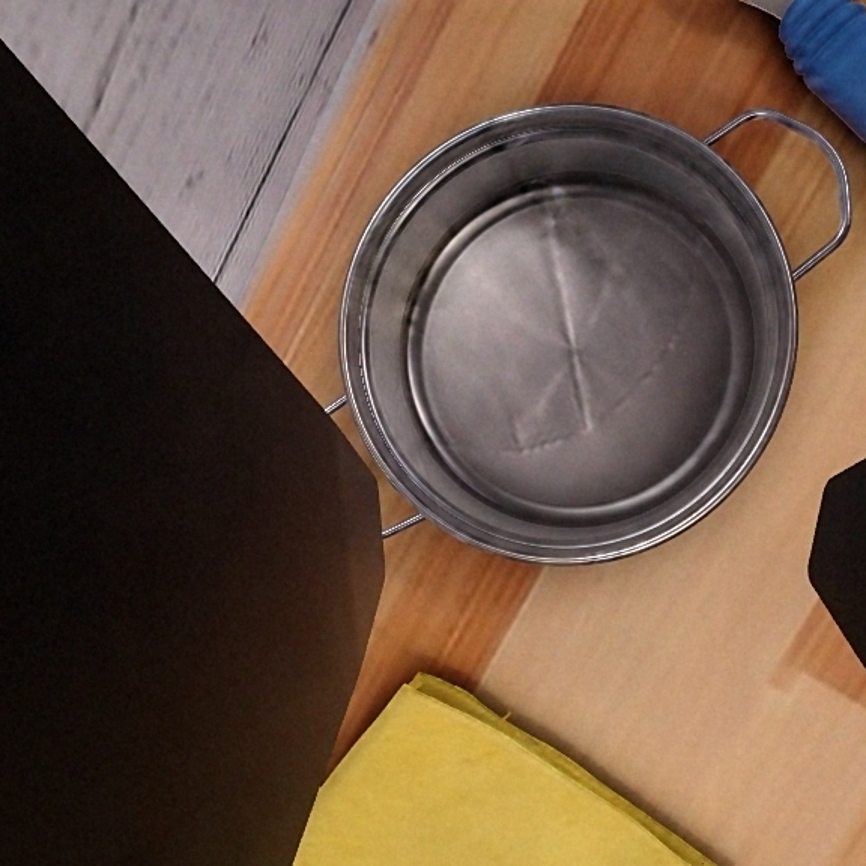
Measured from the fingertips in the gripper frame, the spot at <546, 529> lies 0.0 centimetres to the left, 5.3 centimetres down and 8.4 centimetres forward.
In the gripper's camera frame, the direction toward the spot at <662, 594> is down.
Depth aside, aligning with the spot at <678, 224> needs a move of 3.2 centimetres to the right and 1.3 centimetres up.
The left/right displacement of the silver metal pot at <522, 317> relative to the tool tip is 0.6 centimetres to the left.
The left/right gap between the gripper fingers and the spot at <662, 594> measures 2.9 centimetres to the right.
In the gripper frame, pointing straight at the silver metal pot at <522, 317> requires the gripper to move down.
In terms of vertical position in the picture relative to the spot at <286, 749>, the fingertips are further up.
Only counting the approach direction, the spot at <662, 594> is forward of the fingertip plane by 8.2 centimetres.
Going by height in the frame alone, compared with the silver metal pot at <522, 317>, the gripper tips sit lower.
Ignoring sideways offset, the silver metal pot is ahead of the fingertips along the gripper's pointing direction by 11.7 centimetres.
